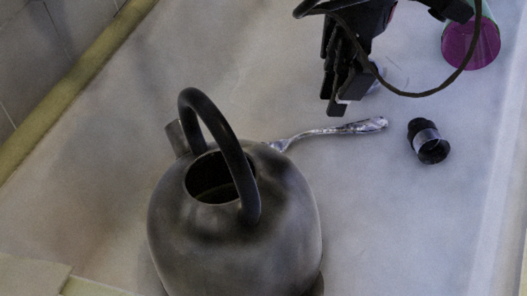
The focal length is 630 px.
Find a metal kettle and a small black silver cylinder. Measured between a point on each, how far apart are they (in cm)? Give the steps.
Metal kettle: at (248, 224), depth ≈ 59.6 cm
Small black silver cylinder: at (417, 129), depth ≈ 77.1 cm
Difference in the image plane ≈ 22.4 cm
Depth difference = 77.1 − 59.6 = 17.5 cm
Total distance = √(difference in the image plane² + depth difference²) = √(22.4² + 17.5²) = 28.4 cm
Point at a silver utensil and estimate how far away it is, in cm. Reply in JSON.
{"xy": [377, 121], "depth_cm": 83.6}
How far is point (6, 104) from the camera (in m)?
0.640
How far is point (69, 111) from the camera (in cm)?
70.1
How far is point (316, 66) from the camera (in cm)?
94.0
